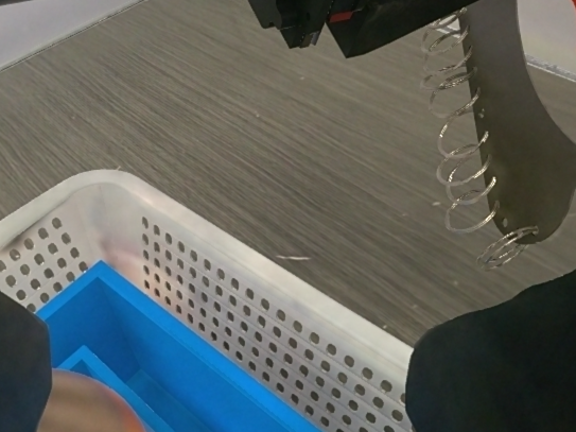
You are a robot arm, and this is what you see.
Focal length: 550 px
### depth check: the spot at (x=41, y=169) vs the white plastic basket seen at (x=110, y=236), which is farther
The spot at (x=41, y=169).

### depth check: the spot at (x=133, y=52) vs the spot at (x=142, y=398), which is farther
The spot at (x=133, y=52).

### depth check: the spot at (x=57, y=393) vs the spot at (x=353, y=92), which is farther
The spot at (x=353, y=92).

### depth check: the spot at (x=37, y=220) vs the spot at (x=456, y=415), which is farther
The spot at (x=37, y=220).

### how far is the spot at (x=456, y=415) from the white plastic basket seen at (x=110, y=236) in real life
Approximately 0.302 m.

